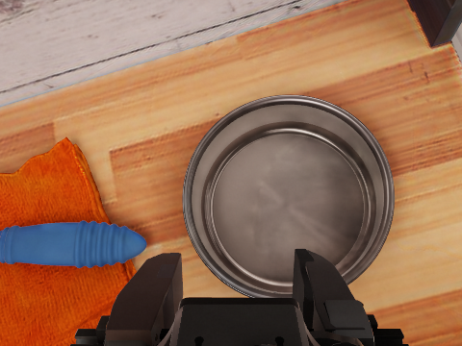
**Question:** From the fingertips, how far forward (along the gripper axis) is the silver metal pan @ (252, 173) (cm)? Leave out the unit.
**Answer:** 7.4

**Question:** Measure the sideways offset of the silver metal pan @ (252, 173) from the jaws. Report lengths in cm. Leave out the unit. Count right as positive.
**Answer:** +0.8

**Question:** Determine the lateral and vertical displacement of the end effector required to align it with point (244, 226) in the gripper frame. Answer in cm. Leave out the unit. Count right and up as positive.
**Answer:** (+0.4, -1.0)

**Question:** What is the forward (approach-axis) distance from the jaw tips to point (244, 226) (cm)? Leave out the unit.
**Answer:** 5.7

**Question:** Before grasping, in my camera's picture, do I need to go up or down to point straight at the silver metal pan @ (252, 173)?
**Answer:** up

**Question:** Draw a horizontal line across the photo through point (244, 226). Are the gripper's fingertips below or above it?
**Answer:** below

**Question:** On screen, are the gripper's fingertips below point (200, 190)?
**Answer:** yes

